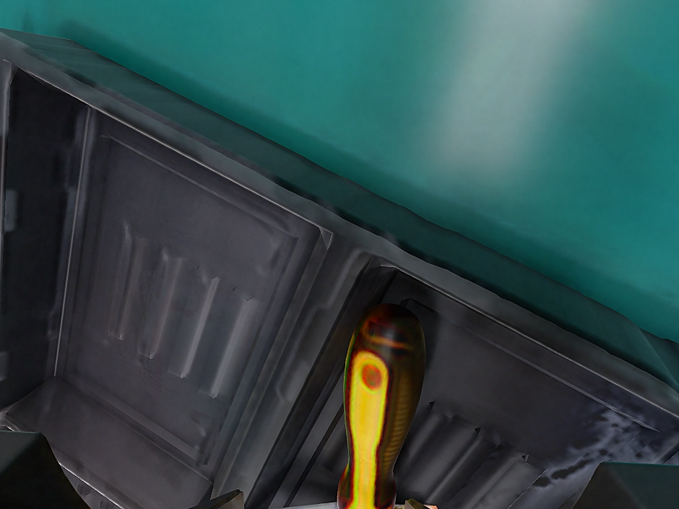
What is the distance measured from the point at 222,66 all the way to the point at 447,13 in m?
0.096

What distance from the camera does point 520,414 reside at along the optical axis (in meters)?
0.183

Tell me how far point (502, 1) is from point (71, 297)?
0.269 metres

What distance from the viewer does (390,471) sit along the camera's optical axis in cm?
18.6

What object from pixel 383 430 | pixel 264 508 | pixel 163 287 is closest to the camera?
pixel 383 430

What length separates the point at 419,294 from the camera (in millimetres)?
176

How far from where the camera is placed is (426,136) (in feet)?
0.537

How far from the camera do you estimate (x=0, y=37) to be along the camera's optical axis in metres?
0.163

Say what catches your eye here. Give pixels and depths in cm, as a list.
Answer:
- yellow handled screwdriver (391, 396): 16.3 cm

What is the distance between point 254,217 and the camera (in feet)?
0.638

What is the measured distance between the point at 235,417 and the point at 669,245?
220 millimetres

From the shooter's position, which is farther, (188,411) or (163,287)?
(188,411)

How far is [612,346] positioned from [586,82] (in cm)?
8.8

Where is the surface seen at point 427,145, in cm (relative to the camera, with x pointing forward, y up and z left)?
(16.5, 4.3, -3.5)

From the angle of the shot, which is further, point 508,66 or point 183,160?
point 183,160

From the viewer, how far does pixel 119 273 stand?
0.757ft

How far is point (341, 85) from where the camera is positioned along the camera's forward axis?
6.61 inches

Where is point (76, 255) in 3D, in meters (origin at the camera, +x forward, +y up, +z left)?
(0.235, 0.000, 0.154)
